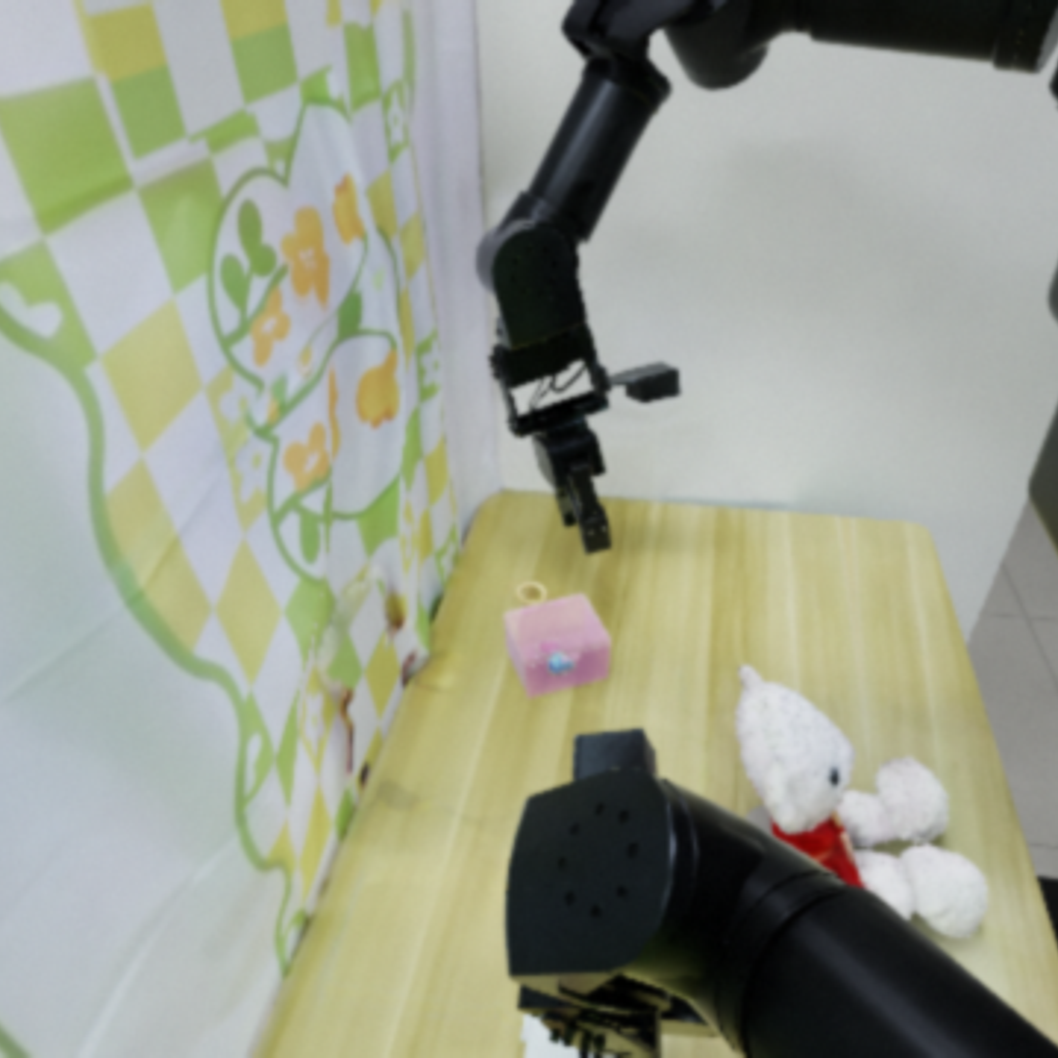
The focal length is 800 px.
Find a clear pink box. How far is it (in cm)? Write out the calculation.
Pixel: (577, 633)
Edge pixels: (508, 657), (608, 632)
Apparent span = sqrt((608 - 508)**2 + (657 - 632)**2) = 103 px
Physical span ~ 11.8 cm
Distance = focal length * physical span / apparent span = 800 * 11.8 / 103 = 91.7 cm
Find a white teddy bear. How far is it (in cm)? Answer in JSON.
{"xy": [815, 762], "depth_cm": 57.9}
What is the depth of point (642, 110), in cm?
72.3
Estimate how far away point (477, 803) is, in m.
0.791
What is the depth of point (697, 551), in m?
1.044
